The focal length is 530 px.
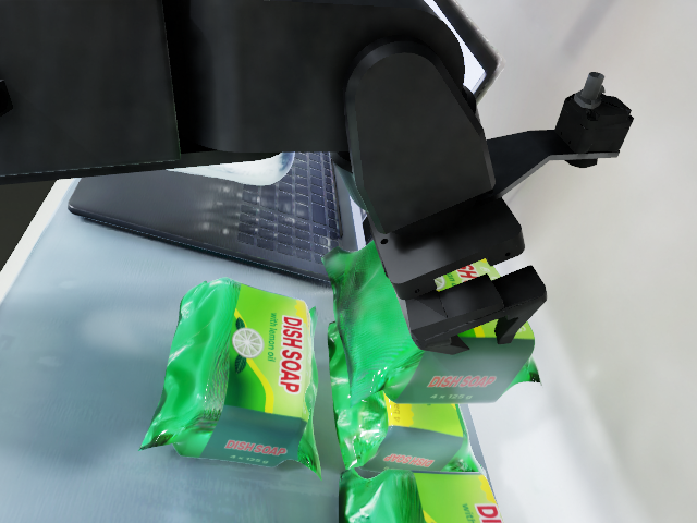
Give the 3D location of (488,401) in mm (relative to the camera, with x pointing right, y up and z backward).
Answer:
(87, -87, -332)

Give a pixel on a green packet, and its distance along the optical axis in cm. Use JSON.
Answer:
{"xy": [214, 400], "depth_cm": 30.9}

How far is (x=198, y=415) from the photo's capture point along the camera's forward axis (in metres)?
0.31

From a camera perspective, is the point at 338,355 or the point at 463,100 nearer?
the point at 463,100

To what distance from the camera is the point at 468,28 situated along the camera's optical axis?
446 mm

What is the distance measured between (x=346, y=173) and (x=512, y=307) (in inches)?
3.92

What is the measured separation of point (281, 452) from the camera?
0.34 metres

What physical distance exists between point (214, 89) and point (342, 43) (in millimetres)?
50

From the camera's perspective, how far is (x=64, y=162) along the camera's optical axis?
0.19 meters

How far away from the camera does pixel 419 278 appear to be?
0.809 feet

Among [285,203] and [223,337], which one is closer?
[223,337]

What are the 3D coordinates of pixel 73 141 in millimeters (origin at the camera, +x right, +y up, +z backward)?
(-96, 42, -186)

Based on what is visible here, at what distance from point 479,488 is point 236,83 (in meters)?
0.29

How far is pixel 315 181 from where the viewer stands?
0.62 meters

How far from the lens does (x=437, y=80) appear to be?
0.645ft

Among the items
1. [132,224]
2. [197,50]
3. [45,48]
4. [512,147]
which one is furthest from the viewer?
[132,224]

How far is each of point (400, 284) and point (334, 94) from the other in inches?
3.61

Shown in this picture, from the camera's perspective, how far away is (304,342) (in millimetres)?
366
